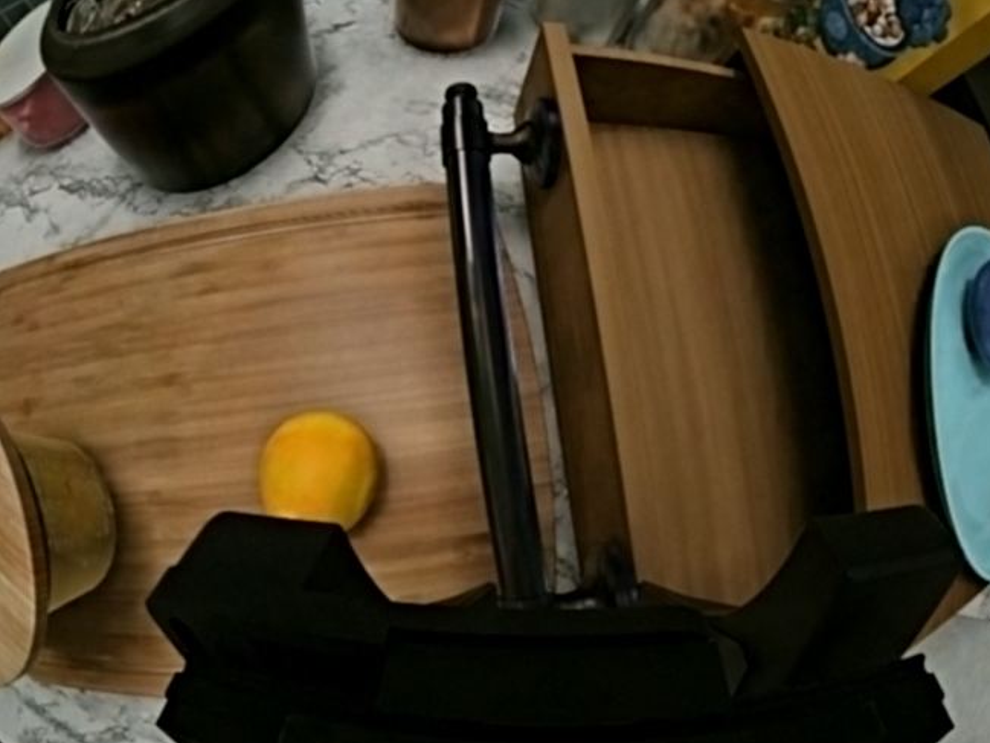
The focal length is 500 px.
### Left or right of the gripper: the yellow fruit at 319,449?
left

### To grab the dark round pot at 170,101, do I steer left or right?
left

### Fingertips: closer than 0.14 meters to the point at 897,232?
nope

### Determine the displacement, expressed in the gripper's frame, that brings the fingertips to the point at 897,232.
0.210 meters to the right / 0.100 meters up / 0.163 meters forward

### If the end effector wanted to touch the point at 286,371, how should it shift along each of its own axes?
0.155 meters to the left / 0.024 meters up / 0.120 meters forward

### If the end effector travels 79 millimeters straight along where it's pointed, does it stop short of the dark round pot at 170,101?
yep

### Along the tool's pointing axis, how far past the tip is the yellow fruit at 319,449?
0.064 meters

